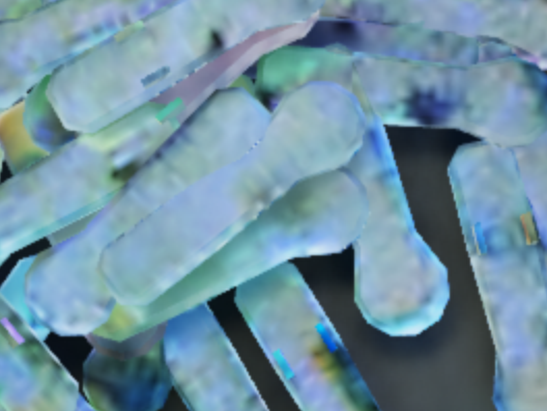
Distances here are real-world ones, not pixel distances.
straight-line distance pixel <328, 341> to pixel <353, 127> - 0.028 meters
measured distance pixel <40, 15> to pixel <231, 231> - 0.040 meters
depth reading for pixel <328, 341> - 0.131 meters
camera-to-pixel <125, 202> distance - 0.130 meters
